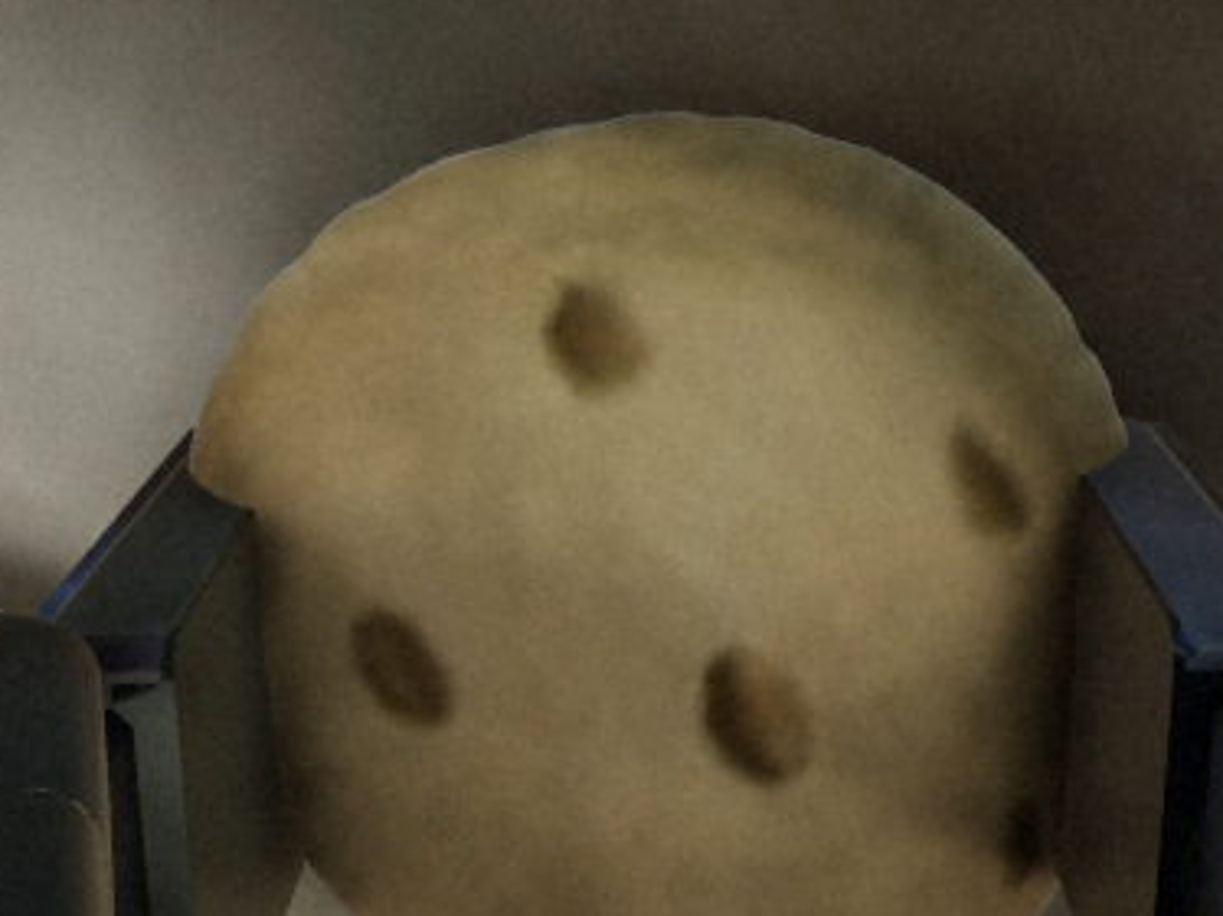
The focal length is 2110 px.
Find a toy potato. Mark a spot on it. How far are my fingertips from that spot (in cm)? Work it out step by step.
Where the fingertips would meet: pixel (679, 583), depth ≈ 12.6 cm
Toy potato: pixel (626, 387), depth ≈ 9.8 cm
Forward = object depth - fingertip depth = 9.8 - 12.6 = -2.8 cm
Right of the fingertips ≈ -0.2 cm
Down from the fingertips ≈ -1.0 cm
Distance = sqrt(forward^2 + right^2 + down^2) = sqrt((-2.8)^2 + (-0.2)^2 + (-1.0)^2) = 3.0 cm
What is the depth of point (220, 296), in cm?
14.1
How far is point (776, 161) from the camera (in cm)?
10.4
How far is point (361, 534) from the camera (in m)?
0.10
